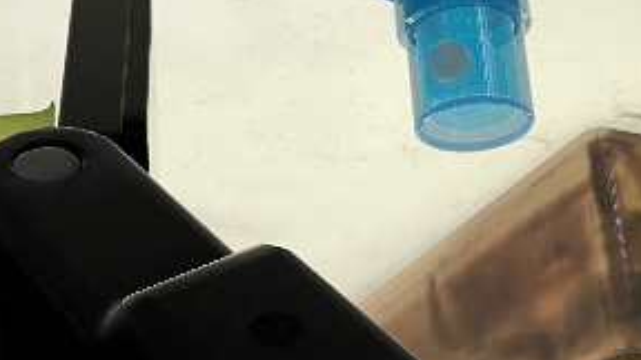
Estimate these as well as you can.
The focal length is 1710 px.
Operator: Measure the straight-line distance from the spot at (x=599, y=32) to the spot at (x=263, y=312). (Unit: centimeters)
Robot: 35.0 cm
Operator: How far is the spot at (x=205, y=167) from me, looking through this camera? (Unit: centimeters)
Robot: 50.1 cm
Operator: Of the spot at (x=254, y=56) and the spot at (x=18, y=267), which sits deeper in the scene?
Robot: the spot at (x=254, y=56)
Operator: Report the depth difference of the spot at (x=599, y=32) with respect to the spot at (x=85, y=272). (Unit: centimeters)
Robot: 32.9 cm
Operator: In this picture, how far from the camera is the spot at (x=67, y=296)? (Unit: centimeters)
Robot: 10.9 cm
